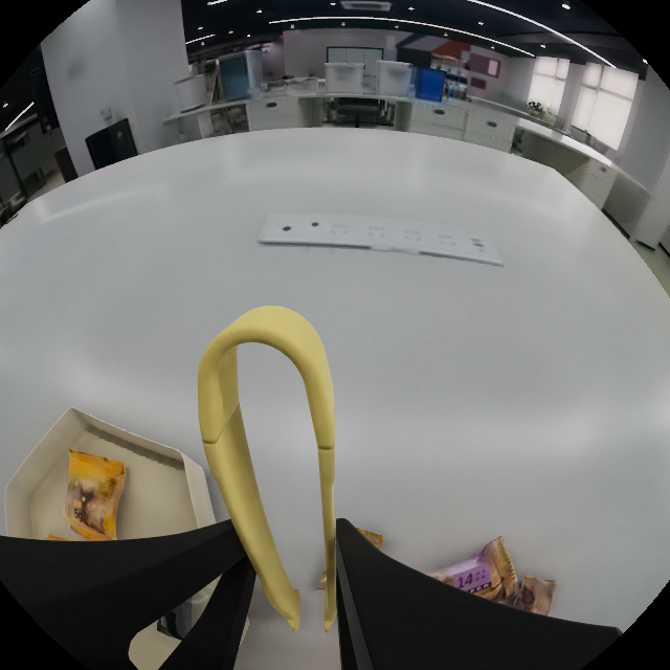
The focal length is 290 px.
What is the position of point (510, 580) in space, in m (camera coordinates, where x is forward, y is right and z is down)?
(0.107, 0.110, 0.154)

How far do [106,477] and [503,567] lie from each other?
0.871 ft

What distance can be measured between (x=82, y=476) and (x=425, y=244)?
387mm

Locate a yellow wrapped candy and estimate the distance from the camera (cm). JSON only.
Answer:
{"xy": [96, 523], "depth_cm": 10.7}

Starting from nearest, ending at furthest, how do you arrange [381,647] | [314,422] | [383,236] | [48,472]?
[381,647]
[314,422]
[48,472]
[383,236]

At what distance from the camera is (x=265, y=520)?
0.225 feet

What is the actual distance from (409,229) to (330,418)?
0.327m

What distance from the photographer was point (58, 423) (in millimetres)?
139

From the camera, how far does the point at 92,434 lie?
6.46 inches

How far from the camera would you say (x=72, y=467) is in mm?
124

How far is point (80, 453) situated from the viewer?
0.138 m

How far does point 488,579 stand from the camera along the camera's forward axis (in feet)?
0.339

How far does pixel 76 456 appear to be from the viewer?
136 mm

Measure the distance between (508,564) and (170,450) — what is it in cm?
22.4

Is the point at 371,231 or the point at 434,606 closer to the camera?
the point at 434,606

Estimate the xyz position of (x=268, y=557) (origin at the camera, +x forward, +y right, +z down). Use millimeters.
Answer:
(66, -20, 66)

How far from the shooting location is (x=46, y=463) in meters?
0.132

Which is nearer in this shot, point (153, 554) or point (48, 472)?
point (153, 554)
